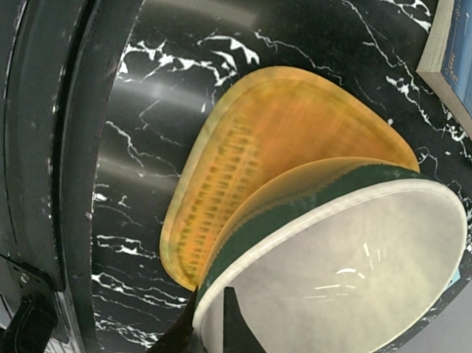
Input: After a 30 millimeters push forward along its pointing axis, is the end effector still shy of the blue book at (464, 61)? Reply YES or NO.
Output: NO
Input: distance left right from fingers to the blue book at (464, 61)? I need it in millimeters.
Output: right 196 millimeters
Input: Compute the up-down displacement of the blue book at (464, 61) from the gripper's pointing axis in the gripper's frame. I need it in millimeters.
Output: up 170 millimeters
